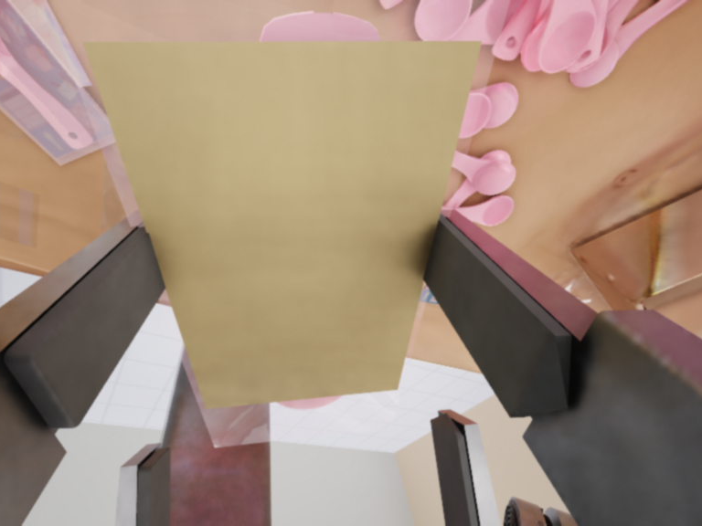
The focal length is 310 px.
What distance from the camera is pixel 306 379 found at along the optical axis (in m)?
0.09

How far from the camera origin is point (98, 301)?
0.04 metres

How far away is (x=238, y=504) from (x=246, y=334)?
0.40 metres

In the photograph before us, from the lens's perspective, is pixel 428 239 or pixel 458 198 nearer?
pixel 428 239

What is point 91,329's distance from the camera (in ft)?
0.13

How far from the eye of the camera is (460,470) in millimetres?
89

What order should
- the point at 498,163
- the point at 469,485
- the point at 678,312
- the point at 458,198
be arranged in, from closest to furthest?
the point at 469,485, the point at 498,163, the point at 458,198, the point at 678,312

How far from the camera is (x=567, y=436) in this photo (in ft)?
0.14

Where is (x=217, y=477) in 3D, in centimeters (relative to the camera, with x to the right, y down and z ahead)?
(-16.5, 25.9, 35.8)

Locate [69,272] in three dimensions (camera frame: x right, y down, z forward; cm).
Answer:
(-4.4, 0.1, 4.3)

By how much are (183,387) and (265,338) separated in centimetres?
42.4

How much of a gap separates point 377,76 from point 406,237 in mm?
33

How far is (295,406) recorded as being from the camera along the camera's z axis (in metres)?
0.10

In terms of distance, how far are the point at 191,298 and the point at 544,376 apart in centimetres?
6.6

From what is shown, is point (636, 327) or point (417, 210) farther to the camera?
point (417, 210)

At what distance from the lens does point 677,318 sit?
1.824ft

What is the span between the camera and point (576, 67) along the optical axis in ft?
0.86

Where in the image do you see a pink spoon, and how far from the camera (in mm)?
(494, 210), 376 mm
